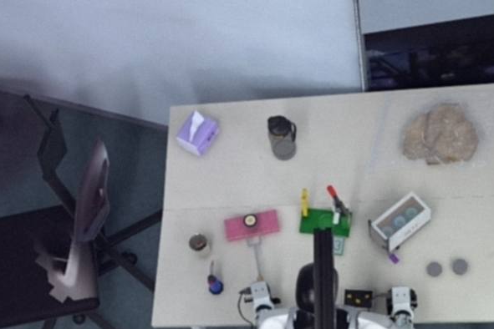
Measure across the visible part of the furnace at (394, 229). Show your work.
True size ≈ 18.6 cm
Edges: (379, 245), (422, 201)
Apparent size = √((422 − 379)² + (245 − 201)²) = 62 px
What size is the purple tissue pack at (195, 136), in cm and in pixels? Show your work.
True size ≈ 12.9 cm
Edges: (186, 150), (208, 117)
Apparent size = √((208 − 186)² + (150 − 117)²) = 40 px
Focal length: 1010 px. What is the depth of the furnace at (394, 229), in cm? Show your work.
Distance = focal length × true size ÷ apparent size = 1010 × 18.6 ÷ 62 = 303.0 cm
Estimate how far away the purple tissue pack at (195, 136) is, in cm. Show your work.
Distance = focal length × true size ÷ apparent size = 1010 × 12.9 ÷ 40 = 325.7 cm
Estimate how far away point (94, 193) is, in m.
3.405
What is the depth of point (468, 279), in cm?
304.5
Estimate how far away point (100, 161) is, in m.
3.337
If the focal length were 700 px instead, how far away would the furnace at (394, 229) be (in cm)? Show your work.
Distance = focal length × true size ÷ apparent size = 700 × 18.6 ÷ 62 = 210.0 cm
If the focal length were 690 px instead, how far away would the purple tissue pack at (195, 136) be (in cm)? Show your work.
Distance = focal length × true size ÷ apparent size = 690 × 12.9 ÷ 40 = 222.5 cm
